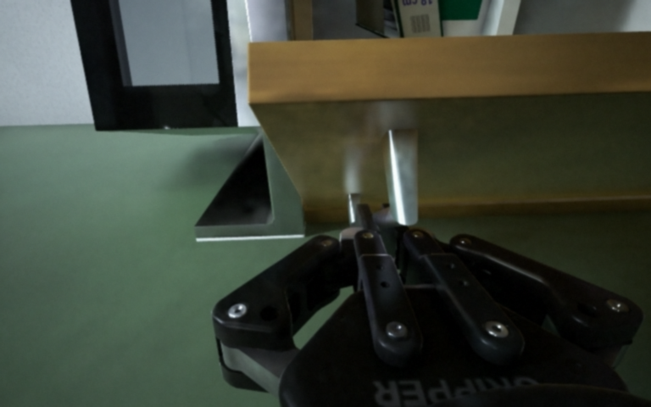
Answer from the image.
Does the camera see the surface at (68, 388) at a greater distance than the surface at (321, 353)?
Yes.
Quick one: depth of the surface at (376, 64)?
8.1 cm.
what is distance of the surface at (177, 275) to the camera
30.5 cm.
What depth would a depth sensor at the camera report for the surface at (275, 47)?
8.1 cm.
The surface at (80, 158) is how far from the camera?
66.9 cm.
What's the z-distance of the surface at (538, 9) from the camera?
49.4 cm.
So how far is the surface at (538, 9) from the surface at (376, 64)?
62.2 cm.
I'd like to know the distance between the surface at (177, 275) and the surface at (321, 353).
28.4 cm.
